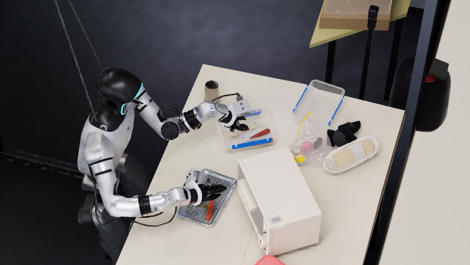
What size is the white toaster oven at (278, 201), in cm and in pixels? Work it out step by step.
Actual size ~ 33.5 cm
Endpoints: (259, 153), (298, 248)
Size in the image = sqrt((298 - 259)**2 + (248 - 153)**2) = 103 px
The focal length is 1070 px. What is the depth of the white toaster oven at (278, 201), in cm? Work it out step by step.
Depth = focal length * actual size / size in the image = 1070 * 33.5 / 103 = 348.0 cm
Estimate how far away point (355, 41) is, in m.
5.17
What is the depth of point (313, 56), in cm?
511.6
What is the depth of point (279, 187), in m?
3.43
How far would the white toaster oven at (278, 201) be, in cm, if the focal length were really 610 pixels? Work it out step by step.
Depth = focal length * actual size / size in the image = 610 * 33.5 / 103 = 198.4 cm
